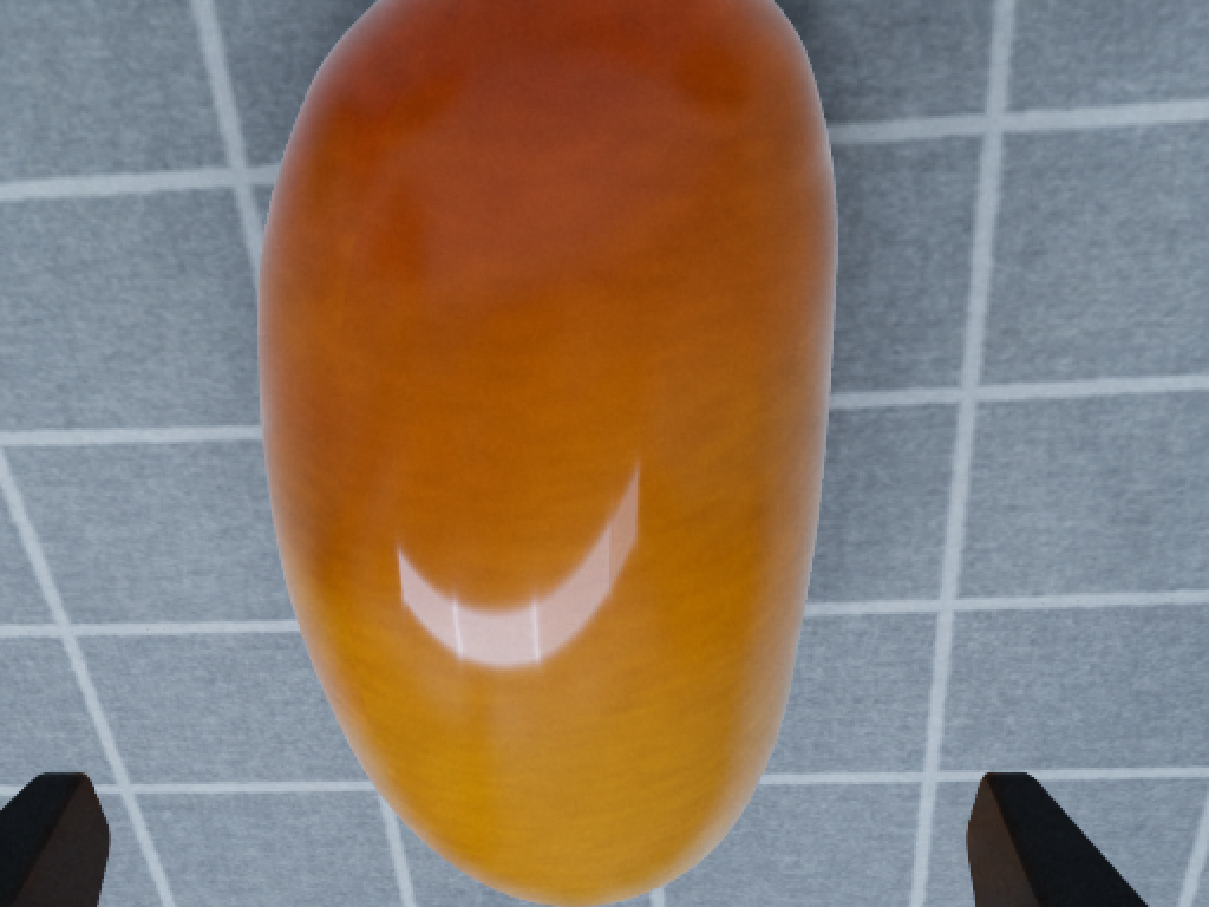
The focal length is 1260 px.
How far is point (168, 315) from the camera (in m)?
0.172
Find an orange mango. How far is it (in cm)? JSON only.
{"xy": [608, 549], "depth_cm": 11.4}
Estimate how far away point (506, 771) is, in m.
0.128
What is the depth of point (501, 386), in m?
0.106
